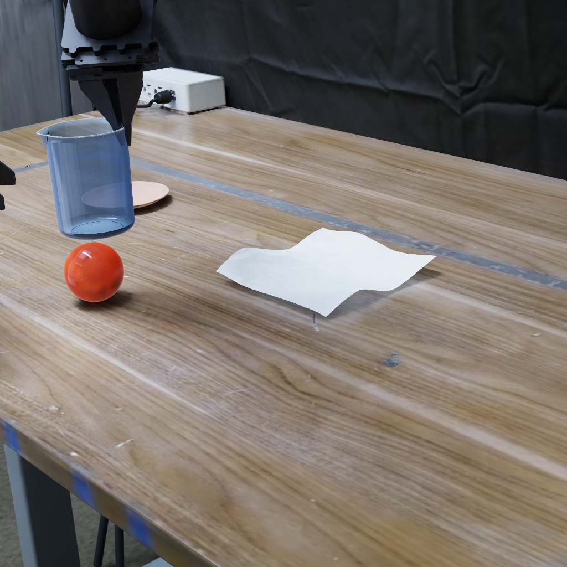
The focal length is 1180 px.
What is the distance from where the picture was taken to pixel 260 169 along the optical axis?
1.465 meters

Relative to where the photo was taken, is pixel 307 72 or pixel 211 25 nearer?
pixel 307 72

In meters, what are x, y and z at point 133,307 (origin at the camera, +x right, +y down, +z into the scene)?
(-0.135, 0.021, 1.069)

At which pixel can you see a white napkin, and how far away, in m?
[336, 274], 1.107 m

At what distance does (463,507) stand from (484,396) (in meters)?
0.150

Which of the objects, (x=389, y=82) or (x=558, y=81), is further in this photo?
(x=389, y=82)

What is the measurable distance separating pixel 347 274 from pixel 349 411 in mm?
268

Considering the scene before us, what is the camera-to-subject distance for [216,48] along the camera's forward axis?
178.7 centimetres

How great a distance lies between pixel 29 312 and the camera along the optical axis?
3.518 ft

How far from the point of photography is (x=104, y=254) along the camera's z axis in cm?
106.2

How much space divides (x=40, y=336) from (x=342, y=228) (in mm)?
362

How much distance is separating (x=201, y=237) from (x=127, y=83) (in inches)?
11.24

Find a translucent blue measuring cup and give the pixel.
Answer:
[103,190]

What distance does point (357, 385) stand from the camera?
0.895 meters

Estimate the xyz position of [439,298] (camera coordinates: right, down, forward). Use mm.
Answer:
(138, 13, 1044)

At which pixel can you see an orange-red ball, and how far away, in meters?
(86, 276), 1.053 meters

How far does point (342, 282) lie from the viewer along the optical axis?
1085 mm

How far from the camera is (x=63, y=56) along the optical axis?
3.191 ft

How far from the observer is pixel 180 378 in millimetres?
925

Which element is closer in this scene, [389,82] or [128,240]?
[128,240]
